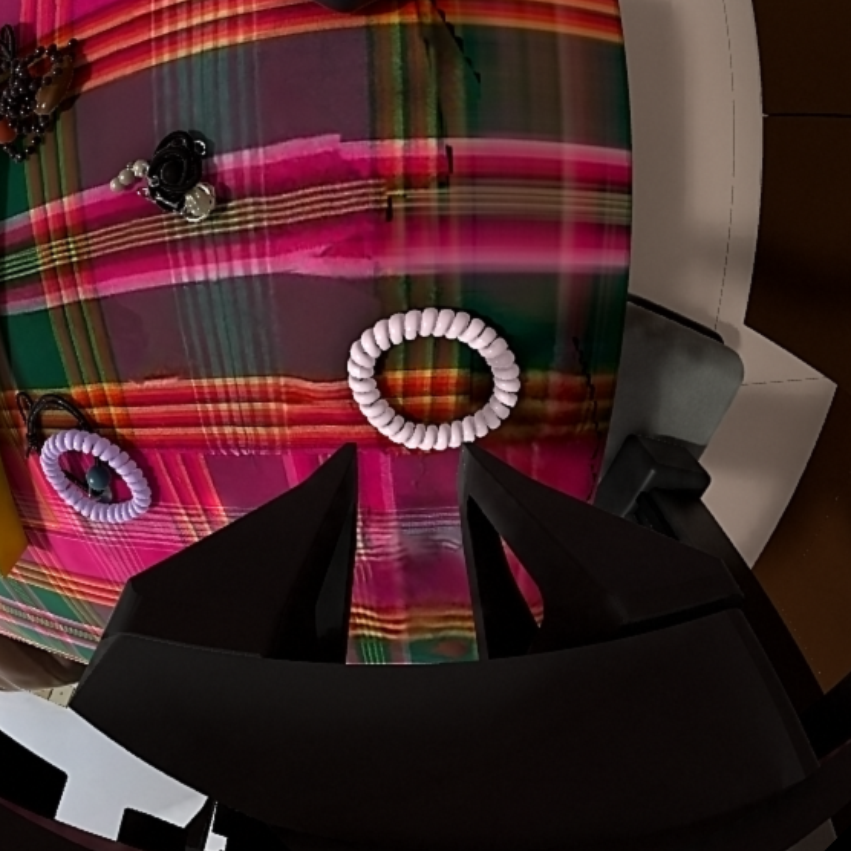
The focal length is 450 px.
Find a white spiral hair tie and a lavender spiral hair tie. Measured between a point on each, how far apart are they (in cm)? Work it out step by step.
White spiral hair tie: pixel (495, 358), depth: about 14.5 cm
Lavender spiral hair tie: pixel (130, 510), depth: about 18.0 cm
Gap in the image plane: about 17.0 cm
Depth gap = 18.0 - 14.5 = 3.5 cm
Total distance = sqrt(gap in the image plane^2 + depth gap^2) = sqrt(17.0^2 + 3.5^2) = 17.4 cm
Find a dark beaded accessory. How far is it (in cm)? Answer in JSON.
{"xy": [9, 104], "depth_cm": 9.6}
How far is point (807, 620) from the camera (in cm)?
71.0
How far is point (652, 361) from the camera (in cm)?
50.2
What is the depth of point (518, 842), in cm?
1.9
